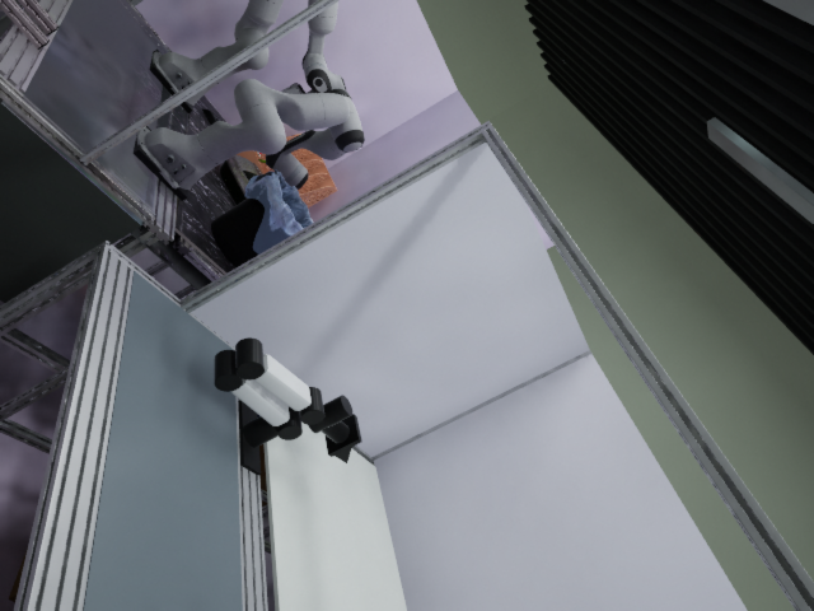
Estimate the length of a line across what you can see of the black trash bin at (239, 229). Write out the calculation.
Physical size ≈ 17.5 cm
Edges: (218, 248), (261, 220)
Size in the image = sqrt((261 - 218)^2 + (248 - 220)^2) = 51 px
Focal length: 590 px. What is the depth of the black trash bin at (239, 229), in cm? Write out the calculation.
Distance from the camera = focal length * physical size / size in the image = 590 * 17.5 / 51 = 202.5 cm
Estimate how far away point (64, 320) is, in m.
2.486
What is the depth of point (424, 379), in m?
2.031
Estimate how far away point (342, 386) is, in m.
1.953
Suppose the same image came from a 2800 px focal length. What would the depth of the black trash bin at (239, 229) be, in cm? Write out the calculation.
Distance from the camera = focal length * physical size / size in the image = 2800 * 17.5 / 51 = 960.8 cm
